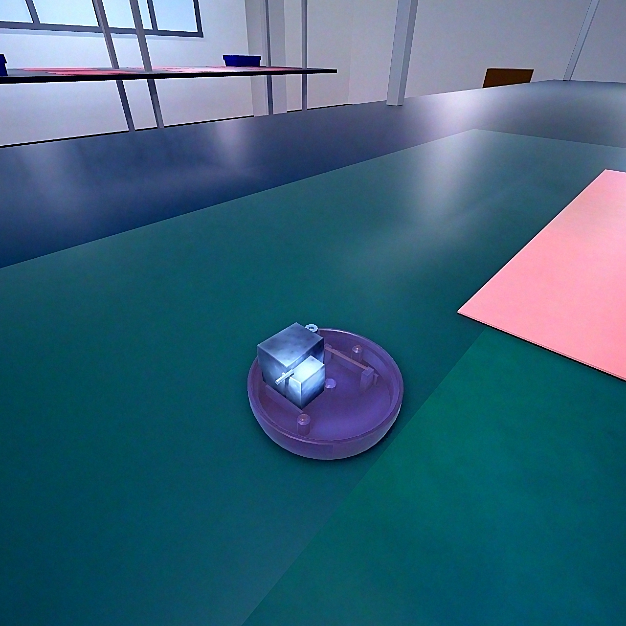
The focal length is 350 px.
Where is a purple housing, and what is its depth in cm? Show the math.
Pixel: (301, 389)
Endpoints: (247, 378), (399, 408)
Apparent size = sqrt((399 - 247)**2 + (408 - 378)**2) = 155 px
Real size ~ 6.2 cm
Distance from the camera = focal length * real size / apparent size = 350 * 6.2 / 155 = 14.0 cm
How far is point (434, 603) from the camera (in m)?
0.100
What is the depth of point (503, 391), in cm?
16.4
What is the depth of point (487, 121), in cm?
84.8
